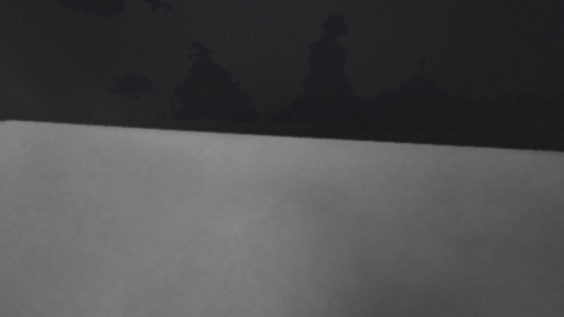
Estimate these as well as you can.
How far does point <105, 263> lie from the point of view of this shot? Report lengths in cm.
23.3 centimeters

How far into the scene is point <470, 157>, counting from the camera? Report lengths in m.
0.275 meters

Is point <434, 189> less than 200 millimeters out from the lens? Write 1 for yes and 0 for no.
0

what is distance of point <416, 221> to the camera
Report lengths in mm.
247 millimeters

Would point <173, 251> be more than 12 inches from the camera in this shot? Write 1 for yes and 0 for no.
0

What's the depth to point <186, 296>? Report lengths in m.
0.221 meters

